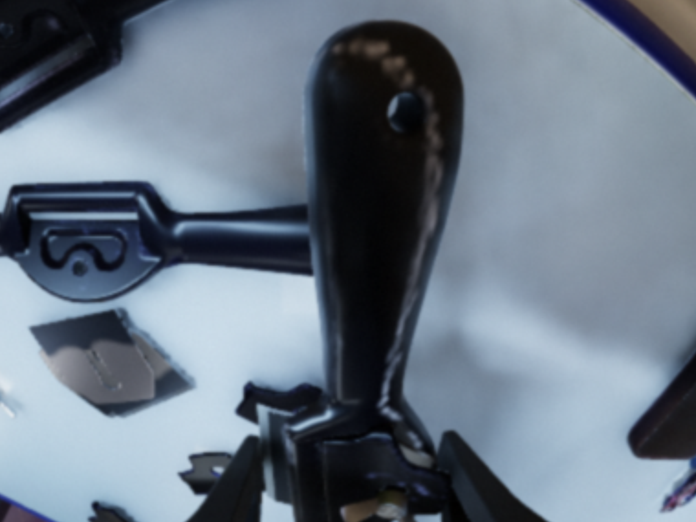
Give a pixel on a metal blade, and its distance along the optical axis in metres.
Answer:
(57,334), 0.154 metres

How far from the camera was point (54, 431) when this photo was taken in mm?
193

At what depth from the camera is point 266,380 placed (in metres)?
0.172

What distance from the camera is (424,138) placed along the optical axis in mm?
64

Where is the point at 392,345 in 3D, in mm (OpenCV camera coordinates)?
(8, 16, 88)

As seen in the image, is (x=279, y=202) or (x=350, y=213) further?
(x=279, y=202)

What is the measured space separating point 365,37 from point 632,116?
112 mm

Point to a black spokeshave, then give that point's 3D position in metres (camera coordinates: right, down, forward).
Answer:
(370, 288), at (0.004, 0.004, 0.076)

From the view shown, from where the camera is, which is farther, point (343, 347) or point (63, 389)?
point (63, 389)

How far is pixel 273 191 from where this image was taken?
134mm

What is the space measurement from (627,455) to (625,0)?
0.230 m

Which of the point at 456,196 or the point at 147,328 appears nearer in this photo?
the point at 456,196

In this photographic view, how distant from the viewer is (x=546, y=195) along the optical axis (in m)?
0.138

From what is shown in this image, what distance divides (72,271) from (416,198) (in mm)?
117

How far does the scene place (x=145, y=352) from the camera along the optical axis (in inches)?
6.29

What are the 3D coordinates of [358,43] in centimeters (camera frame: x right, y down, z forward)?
(0.2, -2.9, 5.8)

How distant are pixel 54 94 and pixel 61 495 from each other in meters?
0.242

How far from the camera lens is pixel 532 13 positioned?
110 millimetres

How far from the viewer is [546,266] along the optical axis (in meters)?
0.152
